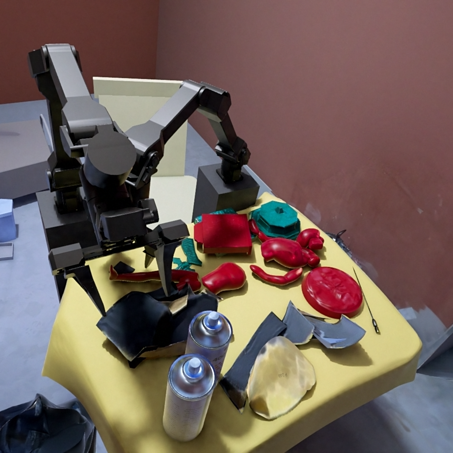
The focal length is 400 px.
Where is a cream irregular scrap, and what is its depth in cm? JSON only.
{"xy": [272, 380], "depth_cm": 72.7}
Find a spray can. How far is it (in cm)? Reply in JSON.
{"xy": [187, 405], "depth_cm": 54.6}
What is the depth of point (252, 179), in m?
1.21
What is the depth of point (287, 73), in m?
1.85
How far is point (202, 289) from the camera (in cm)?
86.7
